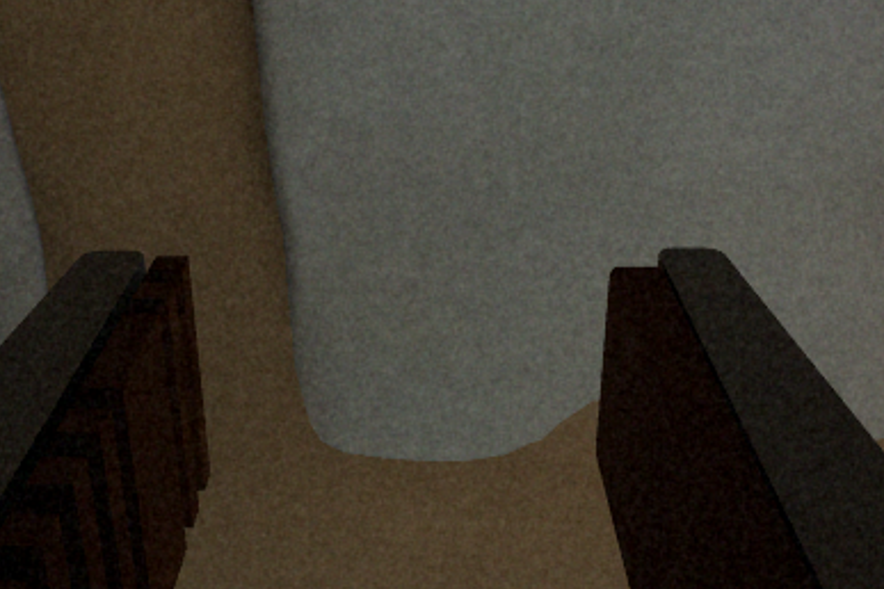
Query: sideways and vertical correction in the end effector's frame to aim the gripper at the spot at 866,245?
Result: It's 7.4 centimeters to the right and 3.4 centimeters down.
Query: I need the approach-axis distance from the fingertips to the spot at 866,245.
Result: It's 10.4 centimeters.
